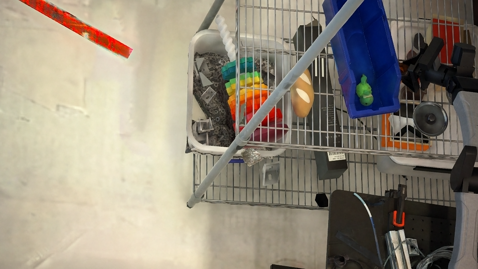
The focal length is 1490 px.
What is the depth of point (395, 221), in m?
3.792
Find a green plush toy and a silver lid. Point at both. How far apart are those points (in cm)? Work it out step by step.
Green plush toy: pixel (363, 92), depth ≈ 389.6 cm
Silver lid: pixel (435, 123), depth ≈ 395.8 cm
Gap across the image ≈ 21.3 cm
Depth gap = 395.8 - 389.6 = 6.2 cm
Straight-line distance = √(gap across the image² + depth gap²) = √(21.3² + 6.2²) = 22.2 cm
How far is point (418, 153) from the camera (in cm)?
392.1
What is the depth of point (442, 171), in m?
4.404
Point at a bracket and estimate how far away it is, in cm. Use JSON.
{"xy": [274, 171], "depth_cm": 444.2}
